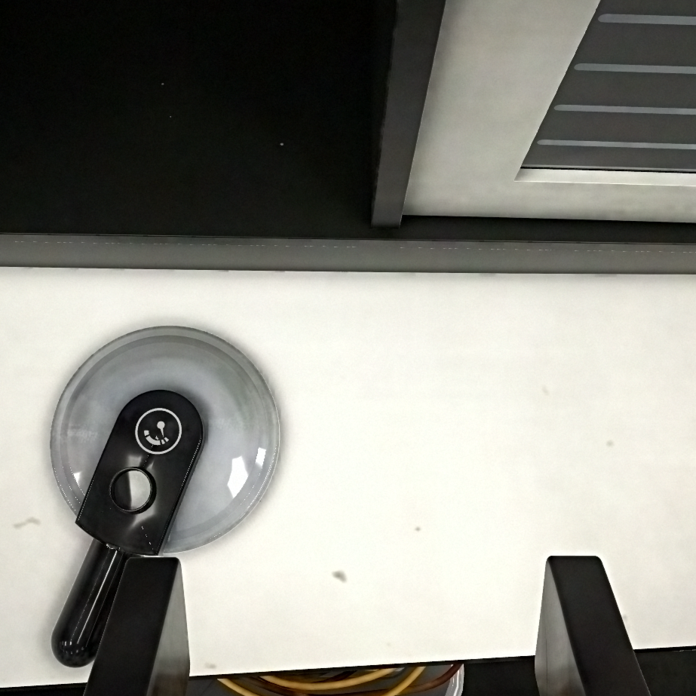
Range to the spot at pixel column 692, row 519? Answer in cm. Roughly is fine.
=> 52 centimetres.
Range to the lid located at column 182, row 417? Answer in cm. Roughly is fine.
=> 50 centimetres.
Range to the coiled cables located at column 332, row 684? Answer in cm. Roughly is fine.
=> 69 centimetres.
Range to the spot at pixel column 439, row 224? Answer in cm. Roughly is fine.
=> 47 centimetres.
